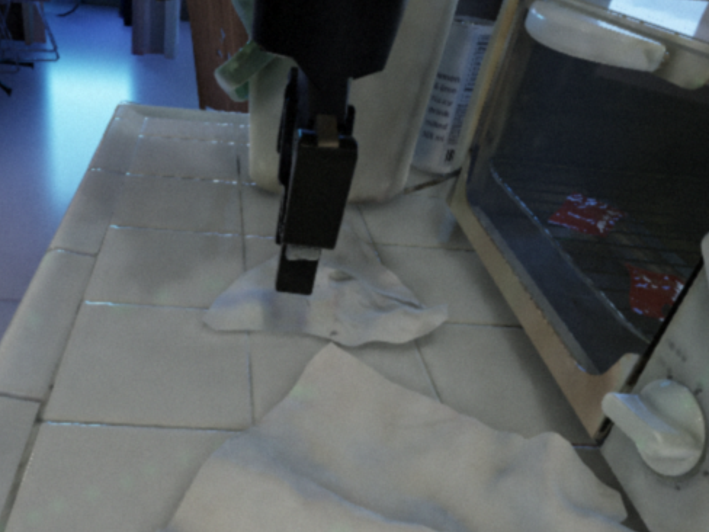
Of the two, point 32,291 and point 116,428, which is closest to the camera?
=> point 116,428
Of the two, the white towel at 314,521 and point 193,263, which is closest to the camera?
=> white towel at 314,521
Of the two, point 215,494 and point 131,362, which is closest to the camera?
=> point 215,494
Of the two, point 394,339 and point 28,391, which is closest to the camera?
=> point 28,391
